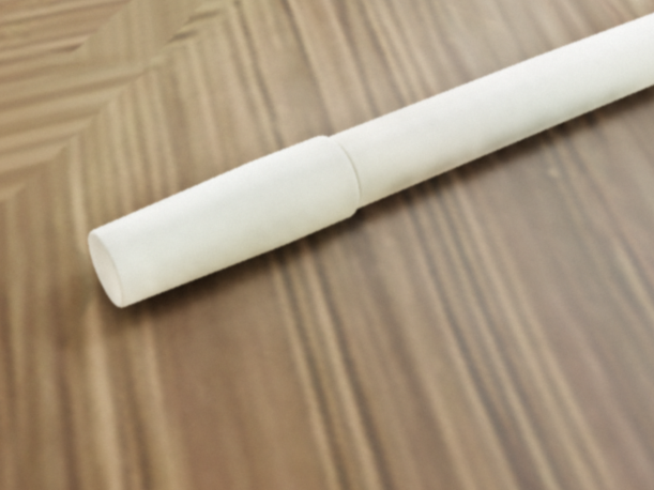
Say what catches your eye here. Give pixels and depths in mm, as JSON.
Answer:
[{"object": "white marker", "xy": [397, 144], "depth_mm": 182}]

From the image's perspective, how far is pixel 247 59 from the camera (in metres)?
0.210

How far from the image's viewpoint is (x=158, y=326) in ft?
0.551

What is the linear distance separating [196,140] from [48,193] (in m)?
0.030

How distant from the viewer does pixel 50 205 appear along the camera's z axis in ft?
0.590

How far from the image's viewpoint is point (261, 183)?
0.557 feet

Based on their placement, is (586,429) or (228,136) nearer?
(586,429)

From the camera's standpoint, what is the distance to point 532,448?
0.539 feet

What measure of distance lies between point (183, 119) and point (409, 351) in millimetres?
65

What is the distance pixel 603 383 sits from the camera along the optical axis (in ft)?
0.570

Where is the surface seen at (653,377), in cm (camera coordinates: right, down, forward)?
(5.5, 2.2, 17.6)

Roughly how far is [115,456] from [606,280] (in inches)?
3.65

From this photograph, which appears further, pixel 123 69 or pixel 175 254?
pixel 123 69

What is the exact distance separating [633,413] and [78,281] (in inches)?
3.73

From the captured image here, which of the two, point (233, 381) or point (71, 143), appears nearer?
point (233, 381)

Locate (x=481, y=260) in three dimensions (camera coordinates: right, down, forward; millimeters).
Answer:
(28, 3, 186)

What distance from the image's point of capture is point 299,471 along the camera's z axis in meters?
0.156

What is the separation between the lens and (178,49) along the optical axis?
0.686 feet
